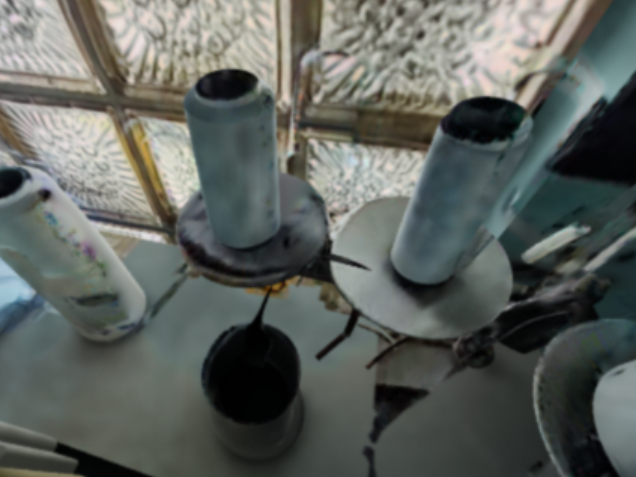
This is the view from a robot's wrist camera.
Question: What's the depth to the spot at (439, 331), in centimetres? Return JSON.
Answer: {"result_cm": 20.4}

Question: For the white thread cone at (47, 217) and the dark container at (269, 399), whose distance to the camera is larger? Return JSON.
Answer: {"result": "dark container"}

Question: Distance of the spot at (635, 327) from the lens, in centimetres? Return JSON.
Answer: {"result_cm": 19.2}

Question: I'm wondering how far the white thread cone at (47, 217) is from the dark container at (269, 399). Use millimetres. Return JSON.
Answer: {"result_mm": 229}

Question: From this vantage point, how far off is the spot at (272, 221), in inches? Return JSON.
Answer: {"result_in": 9.1}

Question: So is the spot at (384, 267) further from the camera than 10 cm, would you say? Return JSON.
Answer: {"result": true}

